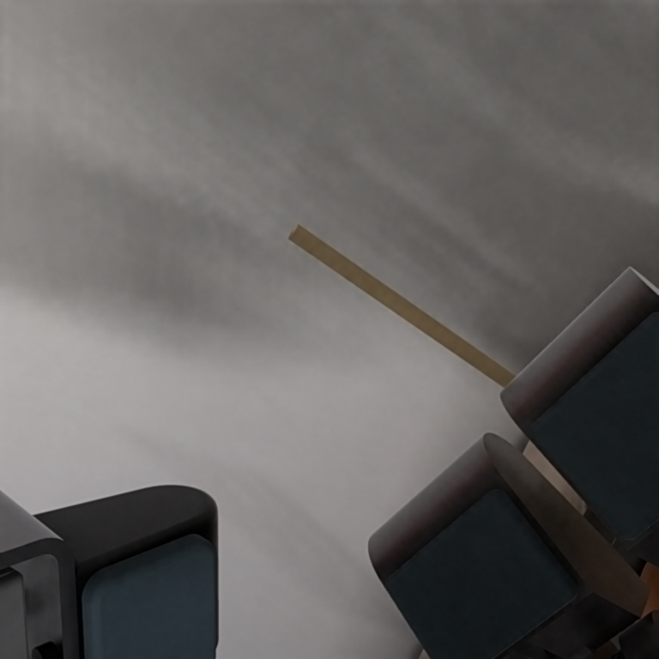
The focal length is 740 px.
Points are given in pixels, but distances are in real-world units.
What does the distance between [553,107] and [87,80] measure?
0.116m

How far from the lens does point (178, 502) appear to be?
0.351 feet

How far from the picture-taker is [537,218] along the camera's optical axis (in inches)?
7.66

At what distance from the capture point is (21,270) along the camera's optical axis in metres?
0.197

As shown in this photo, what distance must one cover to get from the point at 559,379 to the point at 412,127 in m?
0.108

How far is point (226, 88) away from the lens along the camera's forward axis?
18.3 cm

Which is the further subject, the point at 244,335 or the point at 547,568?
the point at 244,335

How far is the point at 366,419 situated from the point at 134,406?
0.219 feet

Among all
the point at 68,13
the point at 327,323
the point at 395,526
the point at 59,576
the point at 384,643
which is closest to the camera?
the point at 59,576

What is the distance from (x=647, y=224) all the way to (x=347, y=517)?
119mm

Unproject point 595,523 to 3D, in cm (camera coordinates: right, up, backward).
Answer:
(5.2, -3.8, -14.5)

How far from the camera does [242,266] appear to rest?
19.8 cm

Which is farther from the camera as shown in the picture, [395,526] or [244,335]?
[244,335]

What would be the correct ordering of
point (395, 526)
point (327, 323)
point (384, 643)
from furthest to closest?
point (384, 643) → point (327, 323) → point (395, 526)

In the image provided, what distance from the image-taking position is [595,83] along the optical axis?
0.603 feet

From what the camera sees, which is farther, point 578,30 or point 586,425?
point 578,30

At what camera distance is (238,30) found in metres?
0.179

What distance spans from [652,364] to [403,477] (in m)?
0.139

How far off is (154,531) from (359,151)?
120mm

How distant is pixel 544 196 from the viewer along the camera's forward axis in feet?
0.632

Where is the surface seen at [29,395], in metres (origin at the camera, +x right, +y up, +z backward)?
(-0.085, -0.019, -0.209)

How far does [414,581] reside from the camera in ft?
0.328

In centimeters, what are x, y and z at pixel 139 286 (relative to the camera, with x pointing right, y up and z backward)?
(-5.1, 1.2, -19.9)
